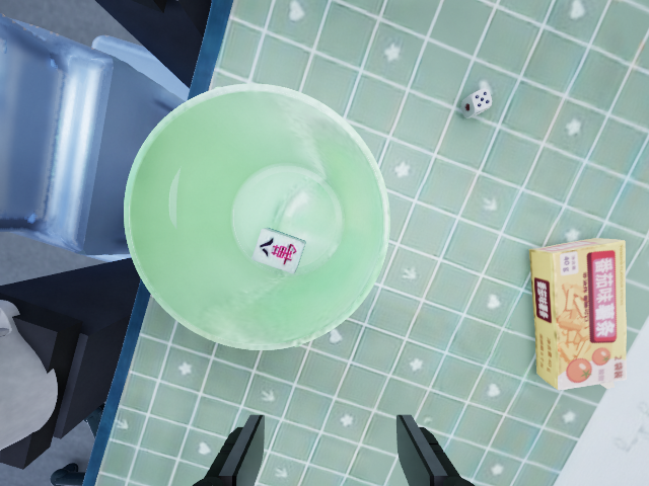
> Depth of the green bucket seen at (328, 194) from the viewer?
232 millimeters
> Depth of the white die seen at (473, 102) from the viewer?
208 millimeters
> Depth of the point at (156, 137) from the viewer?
120 millimeters
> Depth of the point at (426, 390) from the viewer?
261 millimeters
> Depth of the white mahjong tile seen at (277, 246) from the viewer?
216 millimeters
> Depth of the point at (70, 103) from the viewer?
263 millimeters
